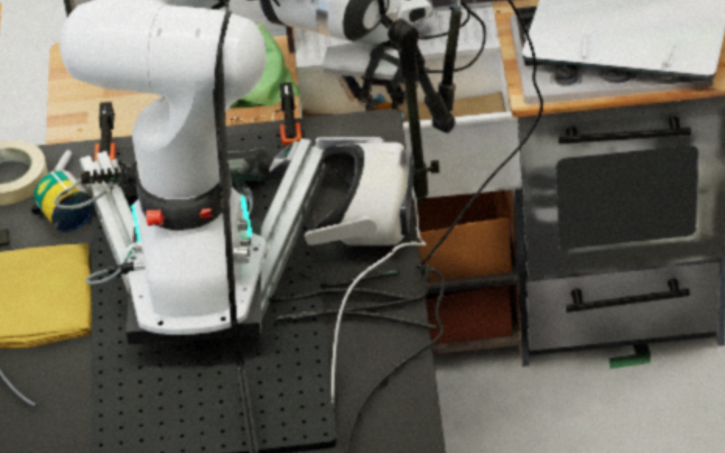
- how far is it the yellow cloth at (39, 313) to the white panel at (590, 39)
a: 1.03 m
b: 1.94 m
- a
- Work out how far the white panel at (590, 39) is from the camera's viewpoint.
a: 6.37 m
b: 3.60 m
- b
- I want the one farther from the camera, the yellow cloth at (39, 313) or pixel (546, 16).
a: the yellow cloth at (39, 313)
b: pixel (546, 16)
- b
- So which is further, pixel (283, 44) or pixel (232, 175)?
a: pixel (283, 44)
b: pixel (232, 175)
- a
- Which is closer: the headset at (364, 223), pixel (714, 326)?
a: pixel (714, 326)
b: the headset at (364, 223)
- b
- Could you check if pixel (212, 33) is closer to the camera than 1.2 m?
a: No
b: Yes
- a
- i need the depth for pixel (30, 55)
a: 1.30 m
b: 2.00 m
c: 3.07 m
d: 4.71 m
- d
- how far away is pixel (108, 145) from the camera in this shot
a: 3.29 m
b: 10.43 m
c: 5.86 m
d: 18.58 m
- a
